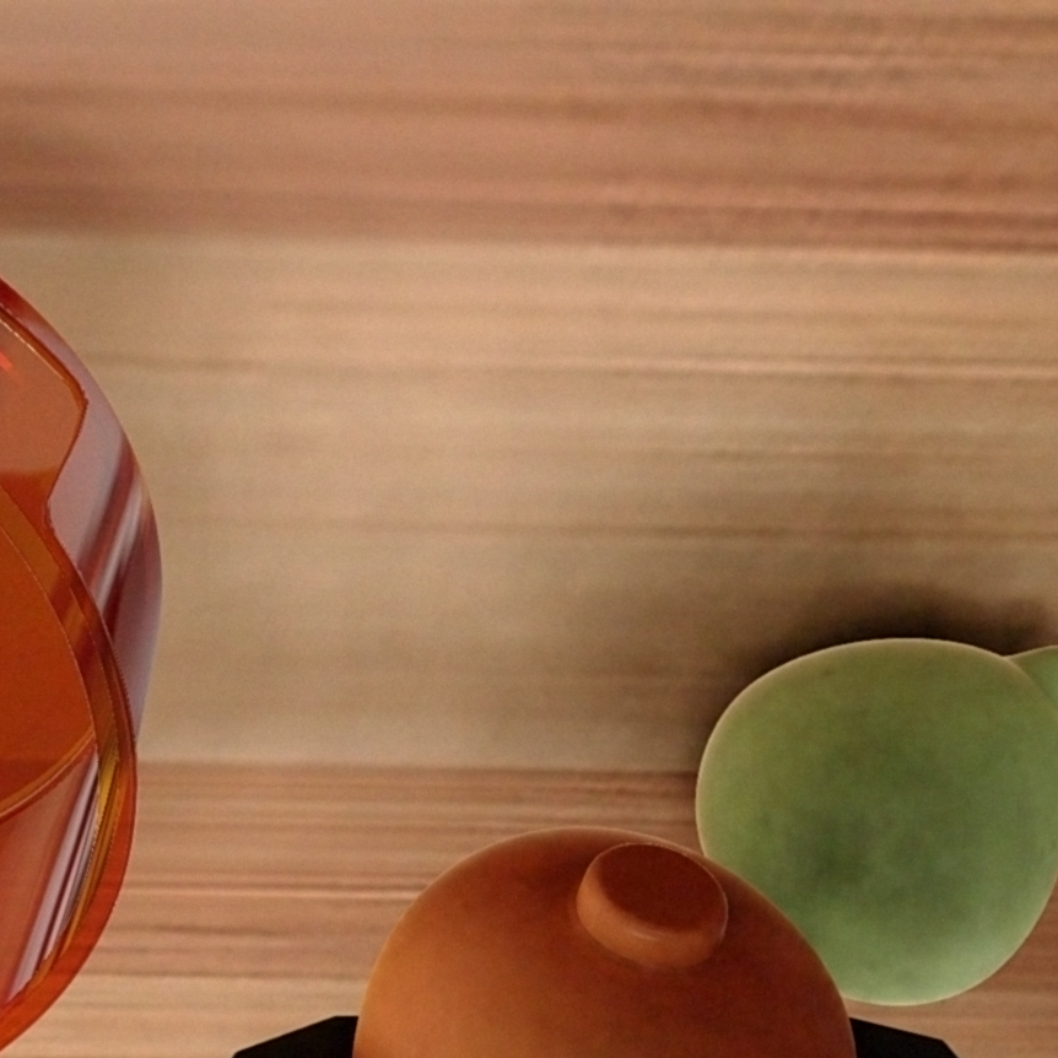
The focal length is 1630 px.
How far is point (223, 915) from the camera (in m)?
0.189
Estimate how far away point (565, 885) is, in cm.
10.3
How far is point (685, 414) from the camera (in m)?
0.161
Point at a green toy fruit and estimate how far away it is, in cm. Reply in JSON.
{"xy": [935, 745], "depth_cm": 14.7}
